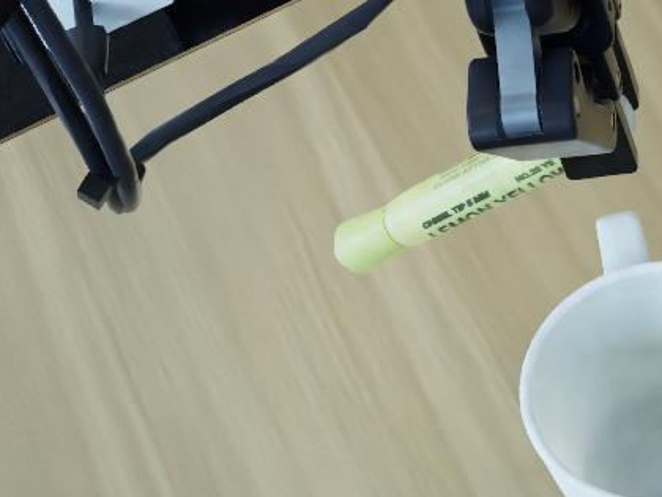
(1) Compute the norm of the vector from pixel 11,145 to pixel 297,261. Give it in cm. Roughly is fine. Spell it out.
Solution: Sixteen centimetres.
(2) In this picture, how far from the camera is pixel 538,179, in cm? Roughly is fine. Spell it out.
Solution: Sixty-two centimetres.
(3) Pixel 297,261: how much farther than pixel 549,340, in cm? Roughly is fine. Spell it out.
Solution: Fifteen centimetres.
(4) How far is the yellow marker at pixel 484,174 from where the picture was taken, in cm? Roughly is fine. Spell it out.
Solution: Sixty-three centimetres.
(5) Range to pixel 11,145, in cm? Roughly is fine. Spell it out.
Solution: Ninety-three centimetres.
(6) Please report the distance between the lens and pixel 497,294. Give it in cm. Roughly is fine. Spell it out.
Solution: Eighty-two centimetres.
